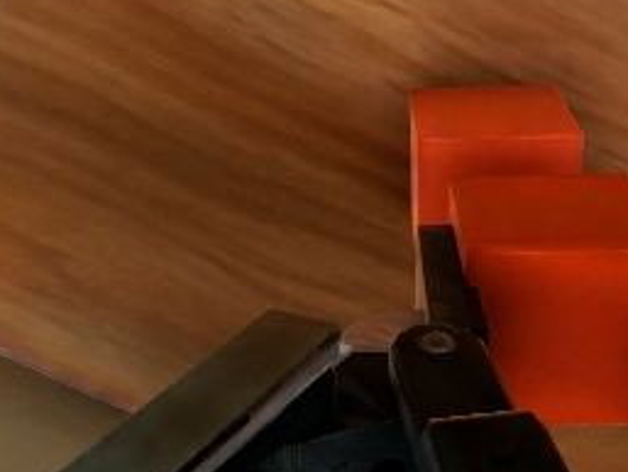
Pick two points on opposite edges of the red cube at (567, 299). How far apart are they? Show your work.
Physical span ≈ 4.0 cm
Opposite edges: (564, 173), (570, 425)
Span in pixels = √((570 - 564)² + (425 - 173)²) = 252 px
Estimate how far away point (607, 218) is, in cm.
15.3
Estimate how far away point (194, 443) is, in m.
0.102
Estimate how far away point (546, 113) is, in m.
0.192
